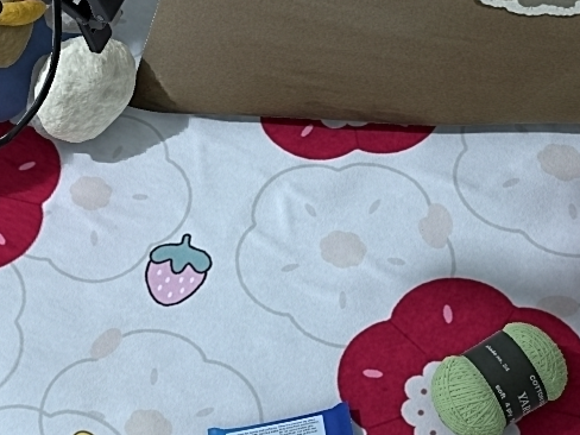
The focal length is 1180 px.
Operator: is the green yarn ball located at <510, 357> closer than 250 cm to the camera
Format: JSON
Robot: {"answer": true}
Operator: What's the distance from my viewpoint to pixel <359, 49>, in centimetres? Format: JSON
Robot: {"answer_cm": 114.6}
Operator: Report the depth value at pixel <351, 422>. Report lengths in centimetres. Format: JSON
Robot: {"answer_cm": 106.3}
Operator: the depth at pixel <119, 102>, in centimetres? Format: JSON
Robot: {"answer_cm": 121.0}
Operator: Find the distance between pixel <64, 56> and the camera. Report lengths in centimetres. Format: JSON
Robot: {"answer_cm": 117.2}
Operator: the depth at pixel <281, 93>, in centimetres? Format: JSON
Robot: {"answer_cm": 120.1}
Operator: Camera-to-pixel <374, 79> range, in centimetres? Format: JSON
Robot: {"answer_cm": 116.1}
